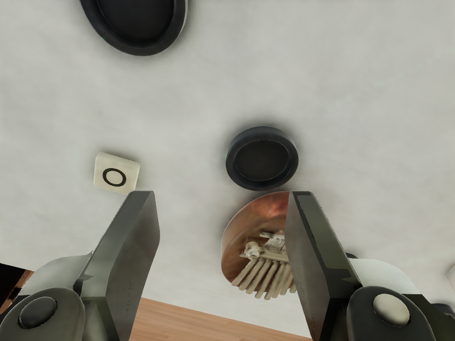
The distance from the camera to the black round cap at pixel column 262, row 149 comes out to 11 cm.
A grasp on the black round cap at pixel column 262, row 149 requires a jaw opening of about 3 cm.
